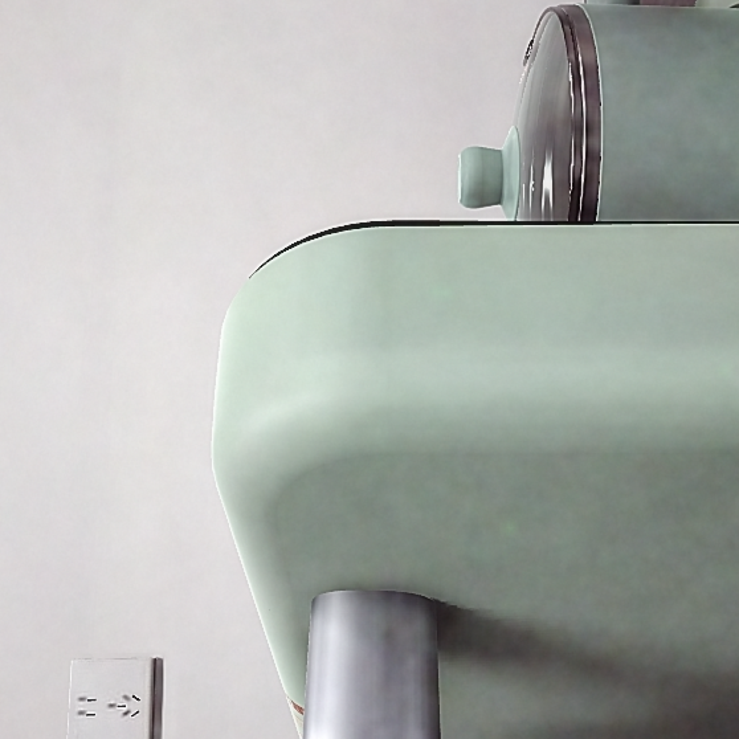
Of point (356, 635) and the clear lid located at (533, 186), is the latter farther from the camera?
yes
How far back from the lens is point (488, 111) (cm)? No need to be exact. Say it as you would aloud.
ninety centimetres
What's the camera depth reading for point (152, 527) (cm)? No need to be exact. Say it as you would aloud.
seventy-eight centimetres
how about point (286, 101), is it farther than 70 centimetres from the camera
yes
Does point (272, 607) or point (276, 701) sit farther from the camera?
point (276, 701)
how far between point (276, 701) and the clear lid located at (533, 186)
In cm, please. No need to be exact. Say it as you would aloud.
fifty-six centimetres
